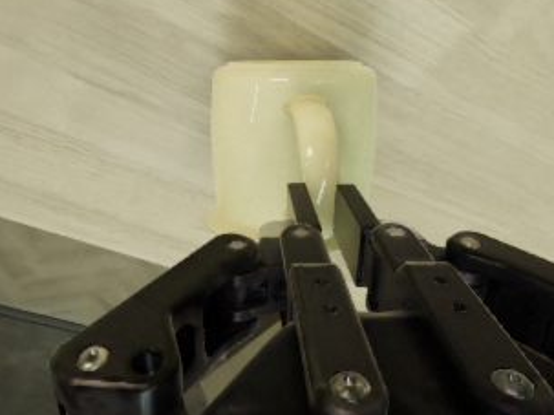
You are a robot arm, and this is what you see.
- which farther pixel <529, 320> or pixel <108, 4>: pixel <108, 4>
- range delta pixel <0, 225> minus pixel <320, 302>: 134 centimetres
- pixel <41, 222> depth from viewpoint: 37 centimetres
